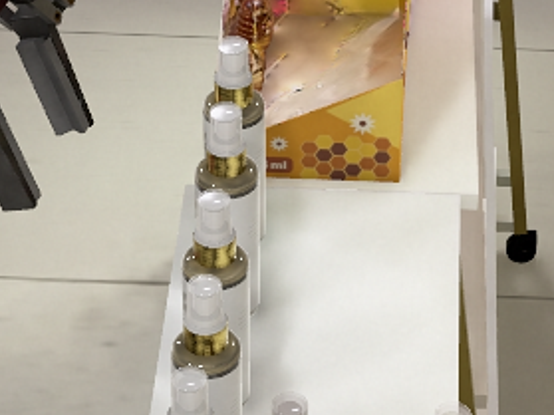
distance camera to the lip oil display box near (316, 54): 6.0 ft
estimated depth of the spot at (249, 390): 5.0 ft
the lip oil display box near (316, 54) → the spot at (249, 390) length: 1.2 ft
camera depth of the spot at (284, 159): 5.6 ft
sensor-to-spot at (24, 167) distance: 4.2 ft
